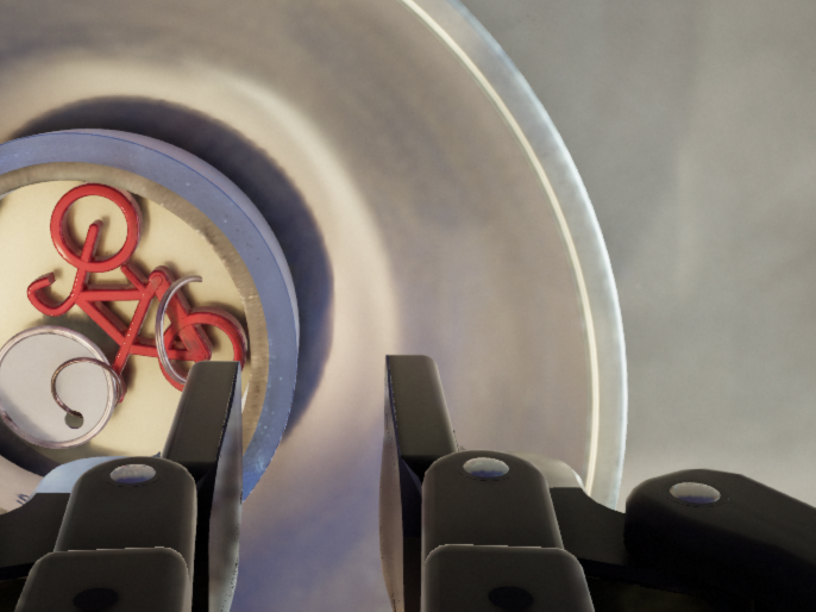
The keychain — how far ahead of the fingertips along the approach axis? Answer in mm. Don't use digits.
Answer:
One hundred nine millimetres
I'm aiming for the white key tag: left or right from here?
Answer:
Left
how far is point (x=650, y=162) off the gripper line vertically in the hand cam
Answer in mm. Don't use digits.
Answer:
Up by nineteen millimetres
